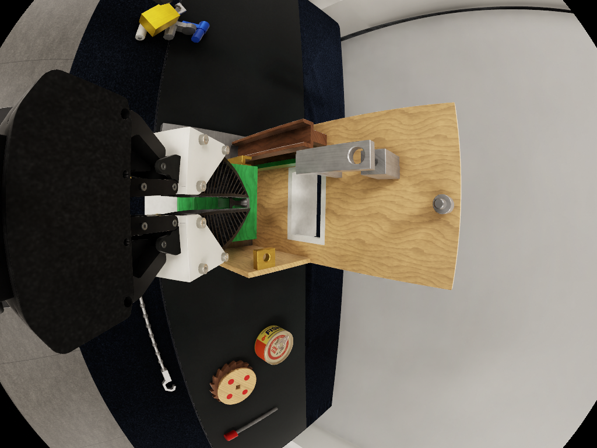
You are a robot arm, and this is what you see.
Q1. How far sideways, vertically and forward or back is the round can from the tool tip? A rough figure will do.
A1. Right by 0 inches; down by 10 inches; forward by 5 inches.

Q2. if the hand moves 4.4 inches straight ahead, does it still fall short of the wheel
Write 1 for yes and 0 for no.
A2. 0

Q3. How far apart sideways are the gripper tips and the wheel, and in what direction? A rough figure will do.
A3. Left by 2 inches.

